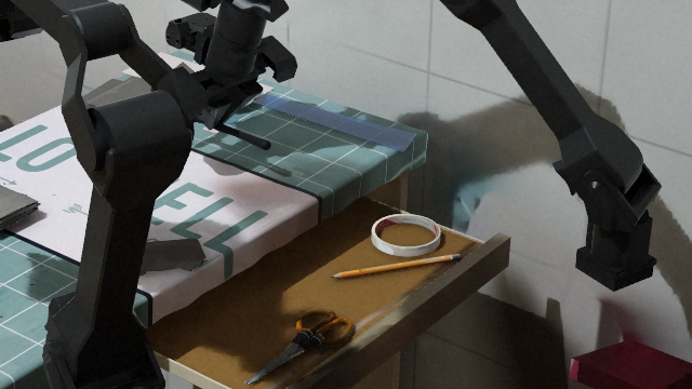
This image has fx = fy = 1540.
| distance from camera to the ruler seen at (342, 122) | 2.02 m |
| distance camera to the black hammer seen at (266, 146) | 1.84 m |
| line length the black hammer seen at (266, 146) to the ruler seen at (342, 122) | 0.20 m |
| camera-to-orange handled scissors seen at (327, 325) distance | 1.75 m |
